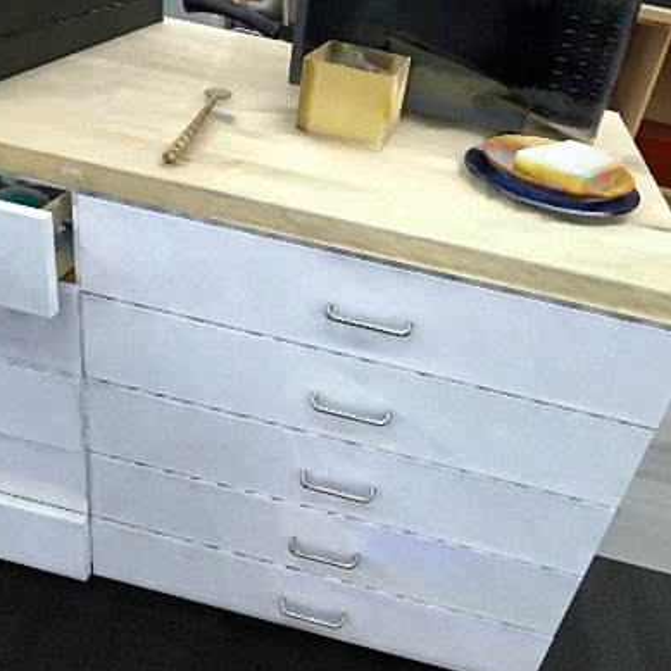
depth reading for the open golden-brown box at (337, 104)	97 centimeters.
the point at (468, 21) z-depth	103 centimeters.
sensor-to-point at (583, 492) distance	94 centimeters.
